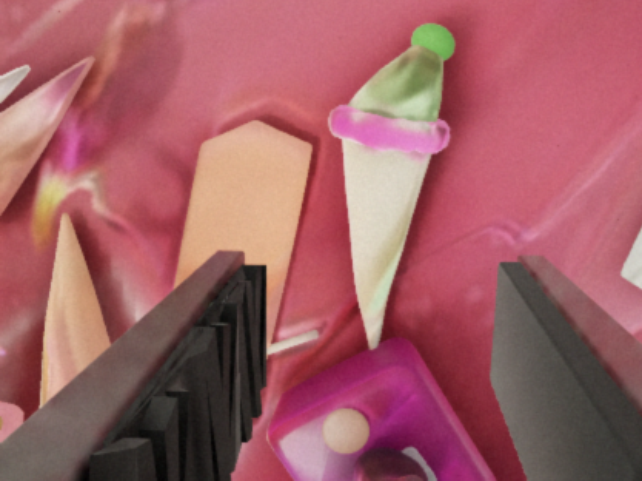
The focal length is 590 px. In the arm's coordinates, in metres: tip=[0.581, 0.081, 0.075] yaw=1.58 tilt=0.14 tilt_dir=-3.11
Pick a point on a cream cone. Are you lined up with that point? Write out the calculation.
Cream cone: pixel (401, 108)
Going straight down, the gripper lands at: (378, 231)
Gap right in the picture ≈ 0.006 m
Gap up in the picture ≈ 0.040 m
Picture right, in the arm's axes = (cos(yaw), sin(yaw)) = (cos(1.58), sin(1.58)) = (-0.009, 1.000)
Picture up, in the arm's axes = (-sin(yaw), cos(yaw)) = (-1.000, -0.009)
Move = gap right · picture right + gap up · picture up = 0.006 · (-0.009, 1.000) + 0.040 · (-1.000, -0.009) = (-0.040, 0.006) m
Goal = tip + move = (0.581, 0.081) + (-0.040, 0.006) = (0.541, 0.087) m
Distance to move = √((-0.040)² + 0.006²) = 0.040 m
Lined up (within 0.02 m)? 0.040 ≥ 0.02, so no
